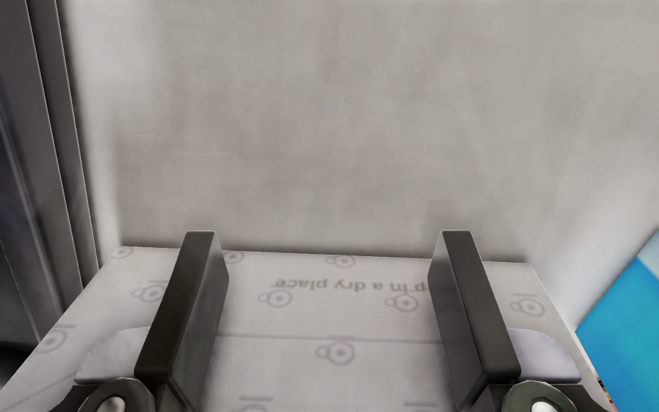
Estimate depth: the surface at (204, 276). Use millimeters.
87
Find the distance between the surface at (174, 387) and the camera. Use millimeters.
72
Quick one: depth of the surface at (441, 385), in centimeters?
9.2
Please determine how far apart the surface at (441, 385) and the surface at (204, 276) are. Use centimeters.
6.3
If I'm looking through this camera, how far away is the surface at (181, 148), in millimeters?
112
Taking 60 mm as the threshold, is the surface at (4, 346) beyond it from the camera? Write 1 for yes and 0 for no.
1
